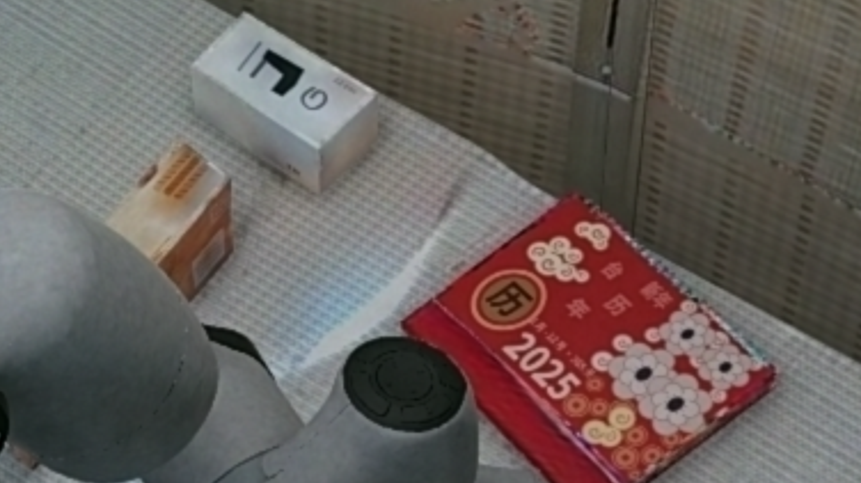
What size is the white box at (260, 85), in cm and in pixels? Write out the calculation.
True span ≈ 14.2 cm
Endpoints: (206, 49), (361, 153)
Apparent span = √((361 - 206)² + (153 - 49)²) = 187 px
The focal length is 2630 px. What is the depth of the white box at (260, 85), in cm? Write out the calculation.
Distance from the camera = focal length · true span / apparent span = 2630 · 14.2 / 187 = 199.7 cm
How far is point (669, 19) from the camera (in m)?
2.056
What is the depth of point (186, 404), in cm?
125.2
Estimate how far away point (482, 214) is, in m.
1.988
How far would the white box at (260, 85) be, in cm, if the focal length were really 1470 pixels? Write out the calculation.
Distance from the camera = focal length · true span / apparent span = 1470 · 14.2 / 187 = 111.6 cm
